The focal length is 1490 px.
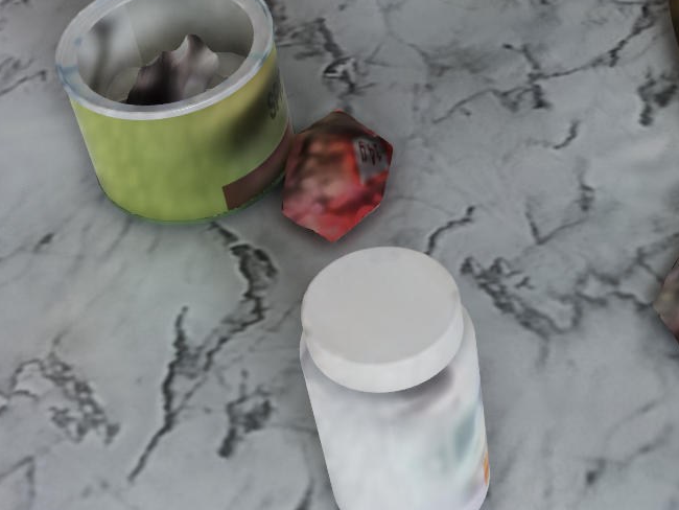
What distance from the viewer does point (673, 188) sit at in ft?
1.902

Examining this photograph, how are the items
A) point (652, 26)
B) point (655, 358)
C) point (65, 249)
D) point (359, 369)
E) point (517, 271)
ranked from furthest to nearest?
1. point (652, 26)
2. point (65, 249)
3. point (517, 271)
4. point (655, 358)
5. point (359, 369)

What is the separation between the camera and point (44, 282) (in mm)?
589

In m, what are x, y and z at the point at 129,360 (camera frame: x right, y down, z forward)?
(-0.079, 0.039, 0.556)

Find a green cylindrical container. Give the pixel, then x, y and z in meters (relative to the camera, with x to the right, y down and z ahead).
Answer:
[163, 61], at (-0.070, -0.077, 0.592)

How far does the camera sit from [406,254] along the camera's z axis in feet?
1.463

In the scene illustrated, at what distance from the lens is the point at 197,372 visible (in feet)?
1.798

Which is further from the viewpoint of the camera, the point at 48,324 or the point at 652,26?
the point at 652,26

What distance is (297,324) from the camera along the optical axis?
558 millimetres

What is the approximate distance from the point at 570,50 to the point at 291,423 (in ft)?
0.723

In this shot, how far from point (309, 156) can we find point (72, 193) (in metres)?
0.102

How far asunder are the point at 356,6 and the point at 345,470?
0.282 meters

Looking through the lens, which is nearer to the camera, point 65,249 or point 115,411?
point 115,411

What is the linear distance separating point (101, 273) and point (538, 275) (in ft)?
0.562

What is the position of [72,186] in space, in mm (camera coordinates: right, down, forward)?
(-112, -29, 624)

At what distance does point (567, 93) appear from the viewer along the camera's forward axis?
2.046ft

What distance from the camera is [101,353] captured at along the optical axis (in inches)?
22.05

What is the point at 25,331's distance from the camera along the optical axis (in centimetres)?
57.2
